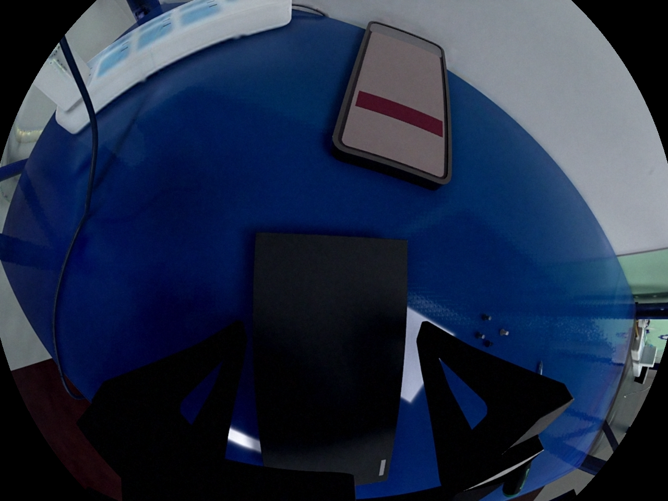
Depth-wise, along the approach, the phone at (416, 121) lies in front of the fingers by 0.069 meters.
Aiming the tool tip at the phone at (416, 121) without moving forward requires 0.055 meters to the right and 0.105 meters up.
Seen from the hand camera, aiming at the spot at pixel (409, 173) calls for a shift up.
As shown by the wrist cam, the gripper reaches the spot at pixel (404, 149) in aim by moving up.
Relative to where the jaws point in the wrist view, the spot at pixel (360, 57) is 0.158 meters up.
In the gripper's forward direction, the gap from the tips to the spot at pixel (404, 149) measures 0.056 meters.
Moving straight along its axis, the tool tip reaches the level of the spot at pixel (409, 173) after 0.048 meters.
